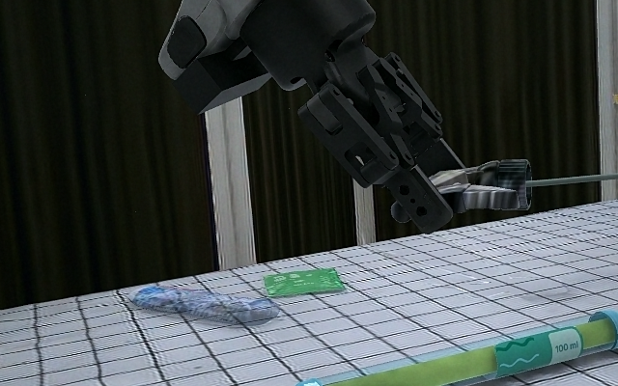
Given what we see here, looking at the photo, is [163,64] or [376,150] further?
[163,64]

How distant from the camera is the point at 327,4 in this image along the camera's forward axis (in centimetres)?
45.7

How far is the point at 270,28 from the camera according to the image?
18.20 inches

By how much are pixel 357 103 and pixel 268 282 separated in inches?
19.68

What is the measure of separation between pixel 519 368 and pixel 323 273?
0.38 metres

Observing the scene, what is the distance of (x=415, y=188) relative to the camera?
1.482 feet

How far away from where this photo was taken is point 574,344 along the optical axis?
23.78 inches

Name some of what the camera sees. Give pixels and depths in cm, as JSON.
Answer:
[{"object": "translucent blue plastic container", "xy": [217, 310], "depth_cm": 79.0}, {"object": "green packet", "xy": [292, 288], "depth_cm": 88.4}]

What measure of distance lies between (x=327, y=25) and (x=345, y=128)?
6.6 centimetres

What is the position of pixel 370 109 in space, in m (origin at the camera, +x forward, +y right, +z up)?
(0.465, 0.036, 0.049)

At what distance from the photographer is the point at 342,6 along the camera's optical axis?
46.0 centimetres

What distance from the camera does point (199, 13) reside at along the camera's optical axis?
478 mm

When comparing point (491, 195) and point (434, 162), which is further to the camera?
point (434, 162)

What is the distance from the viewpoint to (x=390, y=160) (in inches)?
17.05

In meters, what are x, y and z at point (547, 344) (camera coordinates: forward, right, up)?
(0.596, 0.180, -0.115)

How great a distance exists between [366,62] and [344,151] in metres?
0.09

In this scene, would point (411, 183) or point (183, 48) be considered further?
point (183, 48)

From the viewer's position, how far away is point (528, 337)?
59.5 cm
